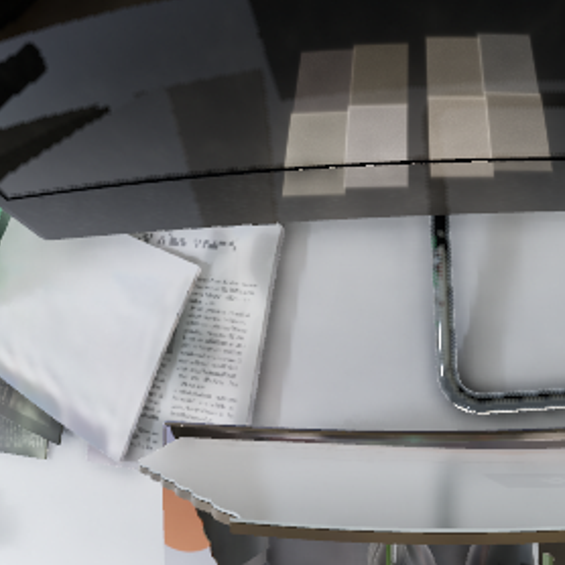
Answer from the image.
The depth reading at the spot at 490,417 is 11.6 inches.
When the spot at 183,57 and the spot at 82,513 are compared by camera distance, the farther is the spot at 82,513.
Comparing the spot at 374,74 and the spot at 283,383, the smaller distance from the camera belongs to the spot at 374,74.
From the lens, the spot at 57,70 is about 7.8 inches away.
